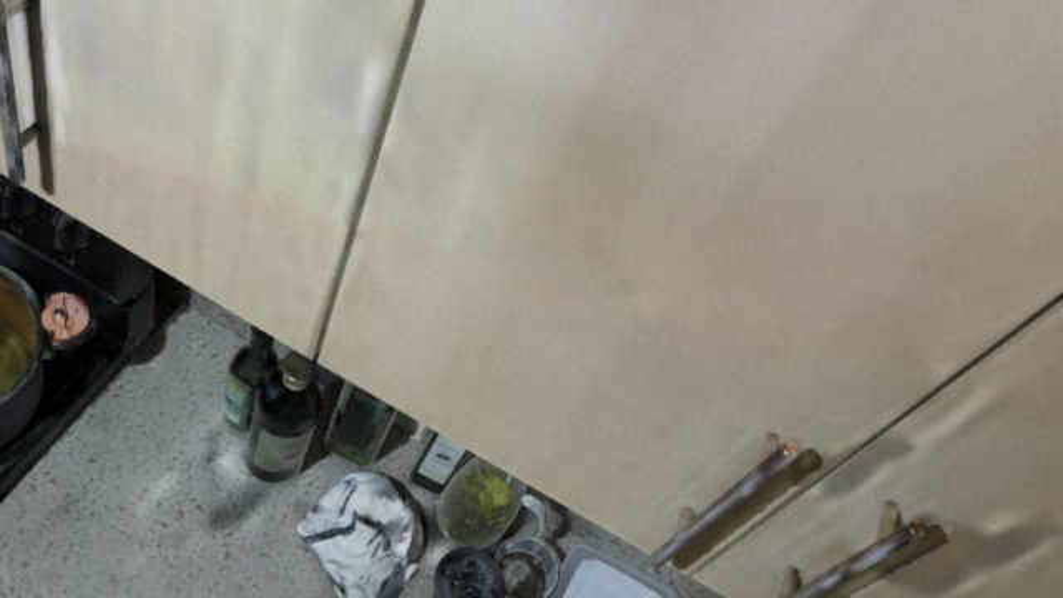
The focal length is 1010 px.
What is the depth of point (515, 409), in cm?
76.7
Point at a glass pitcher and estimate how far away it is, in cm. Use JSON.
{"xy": [469, 504], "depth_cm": 132.3}
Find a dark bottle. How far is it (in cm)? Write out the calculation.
Position in the image: (296, 412)
Endpoints: (252, 420), (311, 434)
Apparent size = √((311 − 252)² + (434 − 420)²) = 61 px
Real size ≈ 7.5 cm
Distance = focal length × real size / apparent size = 1010 × 7.5 / 61 = 124.2 cm
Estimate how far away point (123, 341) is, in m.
1.35
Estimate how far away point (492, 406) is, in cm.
77.6
